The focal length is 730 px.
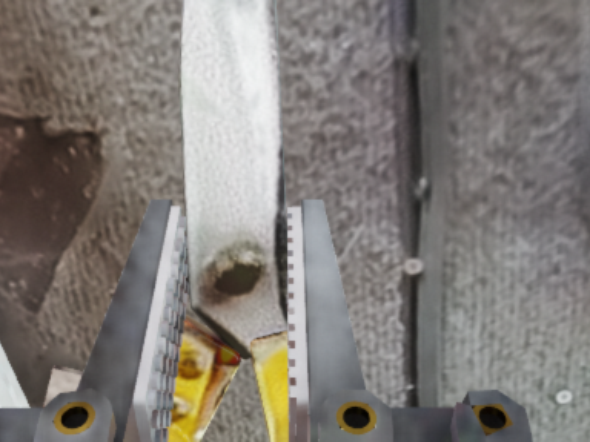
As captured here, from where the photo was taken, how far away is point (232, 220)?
0.160 meters

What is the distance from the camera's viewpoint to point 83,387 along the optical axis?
0.118 meters

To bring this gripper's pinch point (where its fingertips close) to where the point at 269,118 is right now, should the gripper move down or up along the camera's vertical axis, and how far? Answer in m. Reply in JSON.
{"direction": "up", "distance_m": 0.028}

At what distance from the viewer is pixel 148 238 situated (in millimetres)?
149

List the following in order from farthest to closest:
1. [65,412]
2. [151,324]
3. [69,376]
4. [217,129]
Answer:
[69,376], [217,129], [151,324], [65,412]

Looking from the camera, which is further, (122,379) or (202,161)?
(202,161)

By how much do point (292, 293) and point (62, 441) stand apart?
51 mm

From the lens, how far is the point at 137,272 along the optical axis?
14.0cm

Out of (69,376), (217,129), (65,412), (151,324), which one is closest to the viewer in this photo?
(65,412)

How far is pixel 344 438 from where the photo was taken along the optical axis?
0.106 m

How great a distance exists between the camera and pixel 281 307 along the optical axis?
168 millimetres

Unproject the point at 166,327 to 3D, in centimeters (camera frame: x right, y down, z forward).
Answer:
(-2.3, 2.0, 13.3)

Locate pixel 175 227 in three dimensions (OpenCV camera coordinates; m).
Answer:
(-0.025, 0.001, 0.153)

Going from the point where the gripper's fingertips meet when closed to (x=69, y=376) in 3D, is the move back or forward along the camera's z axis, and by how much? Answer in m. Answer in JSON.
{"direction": "forward", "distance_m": 0.125}

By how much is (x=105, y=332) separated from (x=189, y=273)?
0.039 metres

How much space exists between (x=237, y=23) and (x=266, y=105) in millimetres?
17

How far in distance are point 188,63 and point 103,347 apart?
2.30 inches

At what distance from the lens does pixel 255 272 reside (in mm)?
165

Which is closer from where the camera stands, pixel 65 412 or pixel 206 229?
pixel 65 412

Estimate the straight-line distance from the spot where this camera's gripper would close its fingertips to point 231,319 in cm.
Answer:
1.7

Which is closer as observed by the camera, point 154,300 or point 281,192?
point 154,300

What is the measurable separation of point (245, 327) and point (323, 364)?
0.165 ft

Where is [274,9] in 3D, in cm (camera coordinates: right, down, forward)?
(-0.4, -4.1, 14.3)

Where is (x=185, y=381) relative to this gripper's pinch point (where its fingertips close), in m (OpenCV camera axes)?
(-0.013, 0.031, 0.008)

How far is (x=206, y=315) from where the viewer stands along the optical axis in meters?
0.169

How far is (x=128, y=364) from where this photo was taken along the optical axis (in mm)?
122

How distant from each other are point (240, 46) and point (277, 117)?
1.6 centimetres
